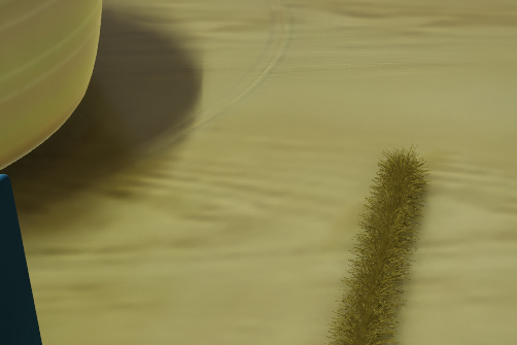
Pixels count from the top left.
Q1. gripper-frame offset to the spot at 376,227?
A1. Right by 0.010 meters; down by 0.048 meters; forward by 0.137 meters.

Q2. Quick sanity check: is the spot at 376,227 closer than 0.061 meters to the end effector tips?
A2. No.

